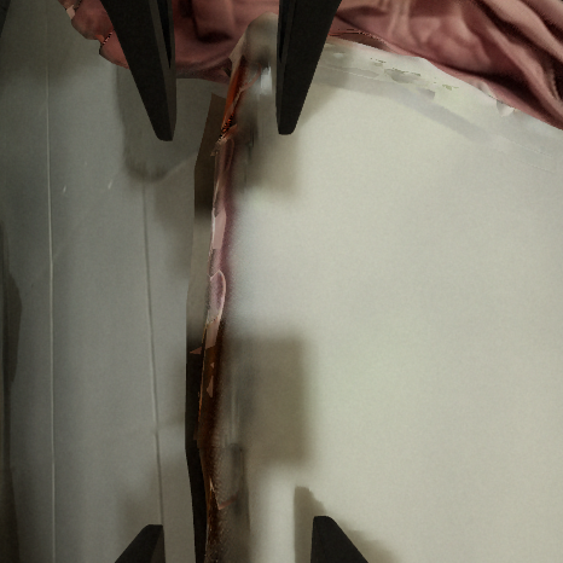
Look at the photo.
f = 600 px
**Please tell me the depth of the surface at x=459, y=213 as seen from the camera. Measure in cm. Digits only.**
18.0

**Please tell me the depth of the surface at x=191, y=175 as seen from the camera. Measure in cm. Digits only.**
29.4

**how far is the surface at x=191, y=175 off the gripper centerline, left or right (cm)? Digits only. Use signs: + is right.**
-2.5

